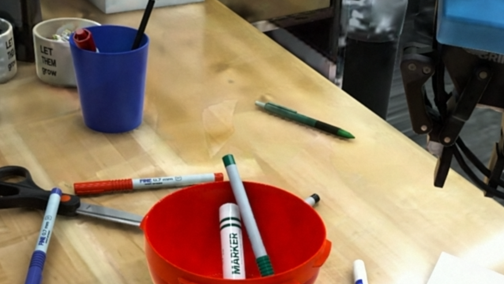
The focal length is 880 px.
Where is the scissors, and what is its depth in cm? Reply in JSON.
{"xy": [25, 198], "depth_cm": 79.2}
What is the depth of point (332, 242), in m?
0.809
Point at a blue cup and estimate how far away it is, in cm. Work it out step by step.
Location: (98, 74)
Opposite edges: (108, 24), (108, 133)
Span in pixels = 133 − 24 = 109 px
Physical span ≈ 11.8 cm
Distance = focal length × physical span ÷ span in pixels = 880 × 11.8 ÷ 109 = 95.3 cm
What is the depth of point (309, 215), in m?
0.701
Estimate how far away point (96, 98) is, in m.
0.915
